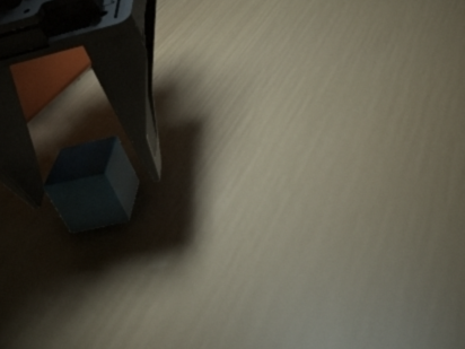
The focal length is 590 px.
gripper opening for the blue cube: 0.043 meters
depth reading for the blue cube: 0.257 meters
